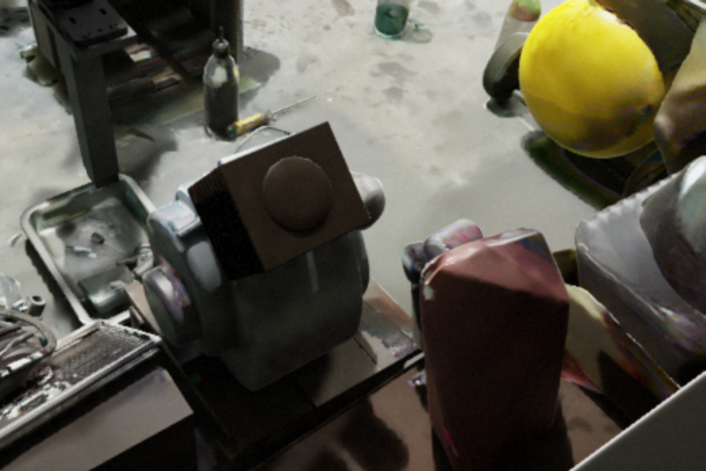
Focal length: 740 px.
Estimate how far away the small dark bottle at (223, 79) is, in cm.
122.6
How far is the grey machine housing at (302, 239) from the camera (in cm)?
80.0
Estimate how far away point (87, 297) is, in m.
1.046
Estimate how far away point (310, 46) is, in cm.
149.7
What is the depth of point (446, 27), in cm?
156.4
